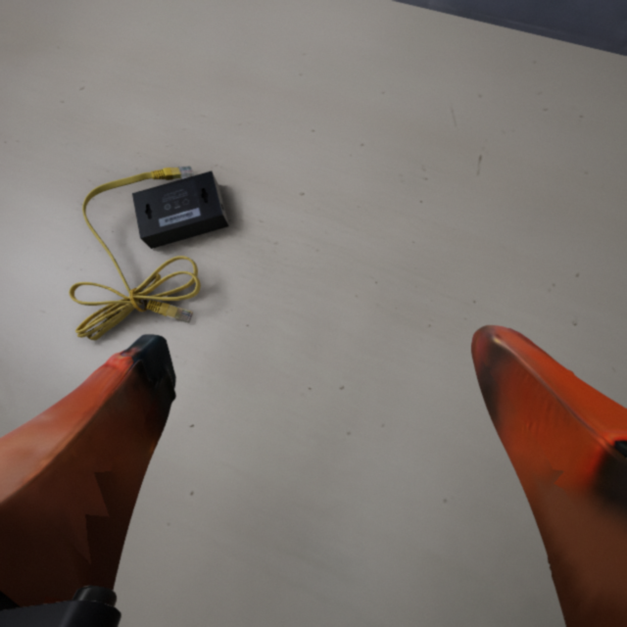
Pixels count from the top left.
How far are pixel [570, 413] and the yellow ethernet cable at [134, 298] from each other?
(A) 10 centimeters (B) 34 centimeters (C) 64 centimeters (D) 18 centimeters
B
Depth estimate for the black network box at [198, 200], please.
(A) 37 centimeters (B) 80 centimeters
A
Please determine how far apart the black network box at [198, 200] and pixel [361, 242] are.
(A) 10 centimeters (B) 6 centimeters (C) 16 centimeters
C
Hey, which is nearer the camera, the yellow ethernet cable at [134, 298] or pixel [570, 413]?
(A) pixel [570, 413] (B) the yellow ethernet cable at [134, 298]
A
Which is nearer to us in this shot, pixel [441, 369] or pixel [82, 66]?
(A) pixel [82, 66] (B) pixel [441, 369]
B
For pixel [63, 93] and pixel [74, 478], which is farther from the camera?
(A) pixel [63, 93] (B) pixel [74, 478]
A
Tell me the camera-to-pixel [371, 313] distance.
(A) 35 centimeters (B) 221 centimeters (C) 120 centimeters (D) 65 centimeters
A
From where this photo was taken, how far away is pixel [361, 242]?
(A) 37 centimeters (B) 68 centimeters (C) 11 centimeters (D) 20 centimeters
A
